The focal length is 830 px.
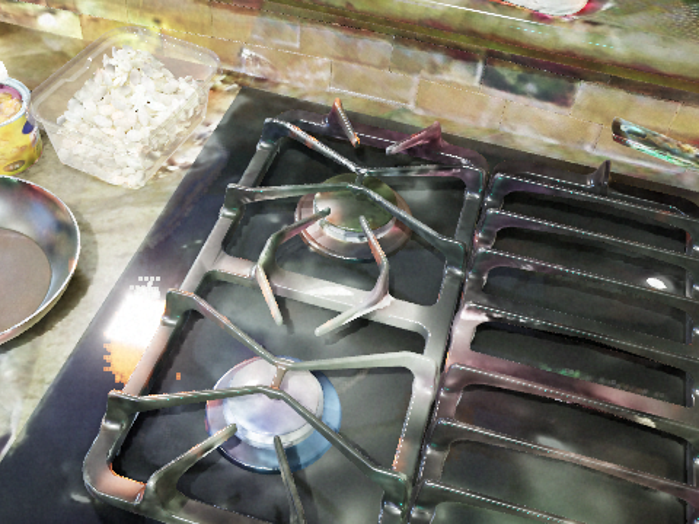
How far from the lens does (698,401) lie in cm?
65.3

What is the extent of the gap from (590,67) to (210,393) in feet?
1.64

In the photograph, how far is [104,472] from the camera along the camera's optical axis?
1.894 ft

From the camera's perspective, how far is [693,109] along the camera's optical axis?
0.84 m

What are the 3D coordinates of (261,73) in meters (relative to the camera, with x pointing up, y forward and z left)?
(0.216, 0.953, 0.101)

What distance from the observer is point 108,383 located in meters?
0.66

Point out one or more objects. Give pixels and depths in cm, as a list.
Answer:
- frying pan (21, 246): 74.7 cm
- grate (104, 482): 57.2 cm

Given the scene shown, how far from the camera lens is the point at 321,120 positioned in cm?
85.7

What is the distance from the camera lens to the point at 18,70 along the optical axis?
3.059 feet

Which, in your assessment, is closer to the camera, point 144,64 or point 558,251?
point 558,251

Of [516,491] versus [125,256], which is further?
[125,256]

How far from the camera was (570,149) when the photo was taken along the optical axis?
0.91 meters

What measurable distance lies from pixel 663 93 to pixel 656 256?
0.20 m

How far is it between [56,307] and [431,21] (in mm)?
429

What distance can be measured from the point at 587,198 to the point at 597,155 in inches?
6.22

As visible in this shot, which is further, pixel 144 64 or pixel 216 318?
pixel 144 64

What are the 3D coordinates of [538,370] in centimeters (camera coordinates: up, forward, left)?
(-8.6, 66.2, -15.0)

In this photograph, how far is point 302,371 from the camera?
25.42 inches
